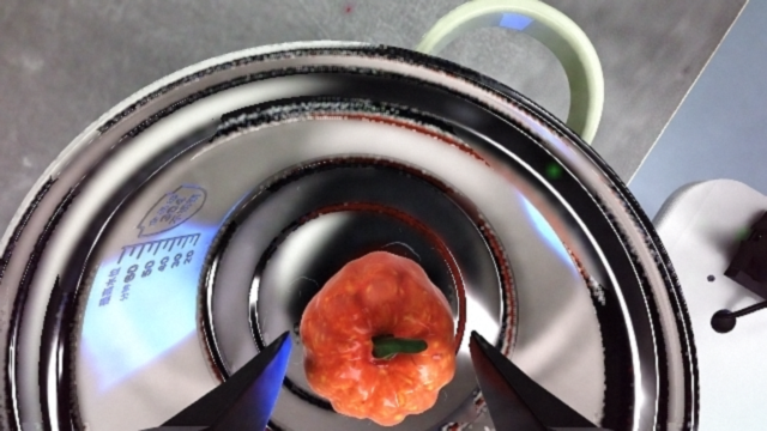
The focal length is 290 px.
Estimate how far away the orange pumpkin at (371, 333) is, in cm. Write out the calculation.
True size ≈ 7.2 cm
Endpoints: (324, 286), (436, 398)
Apparent size = √((436 - 324)² + (398 - 286)²) = 158 px
Depth = focal length · true size / apparent size = 290 · 7.2 / 158 = 13.2 cm
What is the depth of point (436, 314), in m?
0.128
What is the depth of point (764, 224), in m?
0.213
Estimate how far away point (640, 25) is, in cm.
21.2
